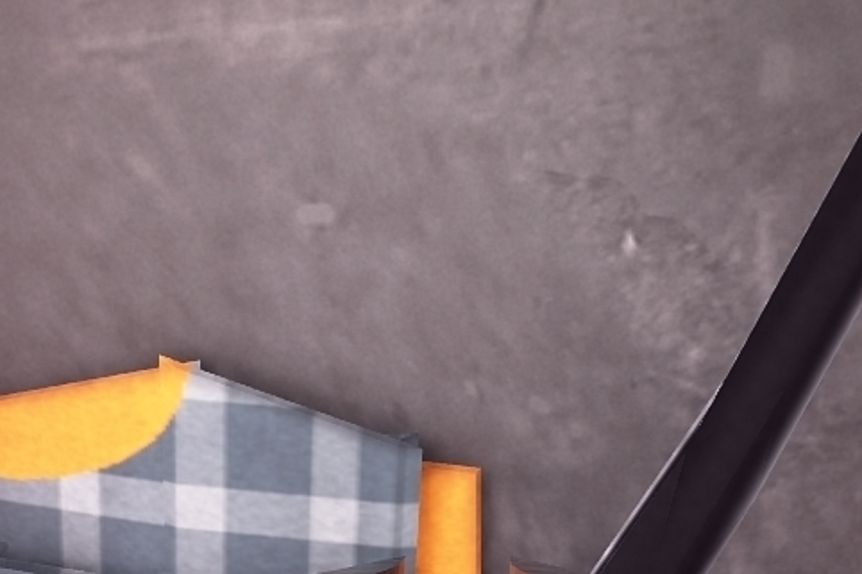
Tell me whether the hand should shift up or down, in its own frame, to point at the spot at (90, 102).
up
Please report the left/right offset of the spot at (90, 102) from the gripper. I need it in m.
0.107 left
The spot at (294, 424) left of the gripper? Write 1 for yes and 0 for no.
1
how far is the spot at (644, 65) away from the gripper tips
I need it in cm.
14.1
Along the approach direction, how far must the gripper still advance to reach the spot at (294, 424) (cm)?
3.7
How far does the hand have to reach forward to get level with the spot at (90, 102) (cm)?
4.7
